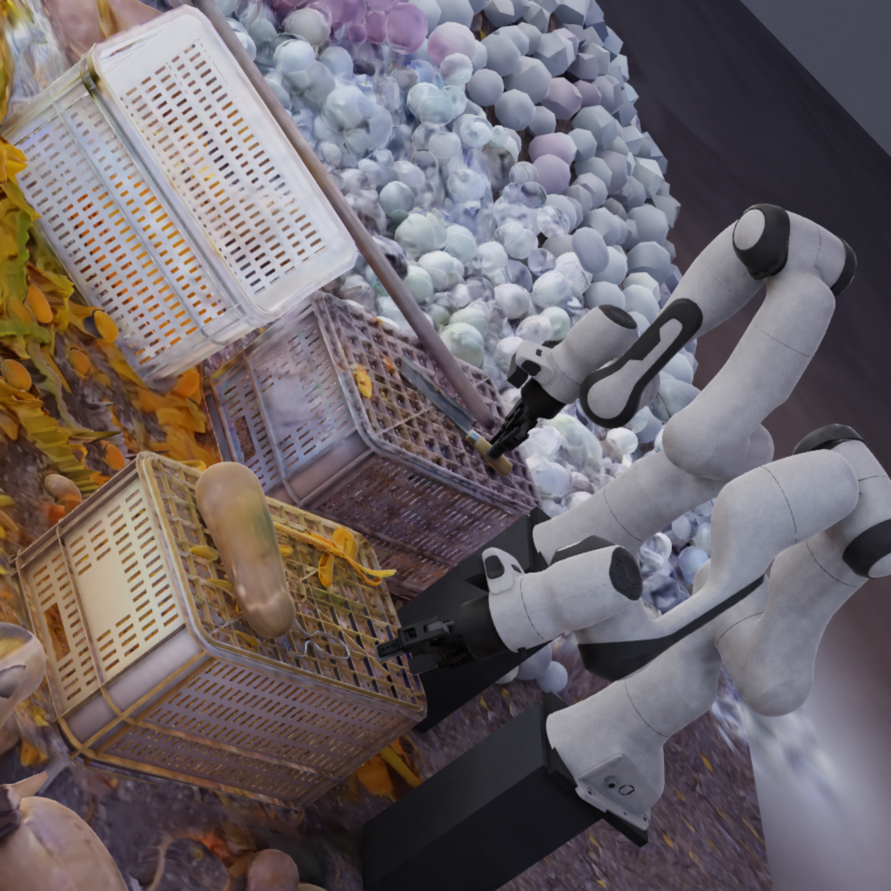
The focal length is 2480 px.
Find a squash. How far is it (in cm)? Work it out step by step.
Position in the image: (246, 544)
Opposite edges: (218, 462), (277, 638)
Apparent size = √((277 − 218)² + (638 − 462)²) = 186 px
Physical size ≈ 26.7 cm
Distance = focal length × physical size ÷ apparent size = 2480 × 26.7 ÷ 186 = 356.0 cm
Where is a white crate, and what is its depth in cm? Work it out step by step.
Position in the image: (165, 30)
Opposite edges: (80, 58), (257, 327)
Apparent size = √((257 − 80)² + (327 − 58)²) = 322 px
Physical size ≈ 51.3 cm
Distance = focal length × physical size ÷ apparent size = 2480 × 51.3 ÷ 322 = 395.1 cm
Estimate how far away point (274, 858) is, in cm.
350.7
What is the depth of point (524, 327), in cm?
509.8
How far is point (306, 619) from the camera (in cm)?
351.5
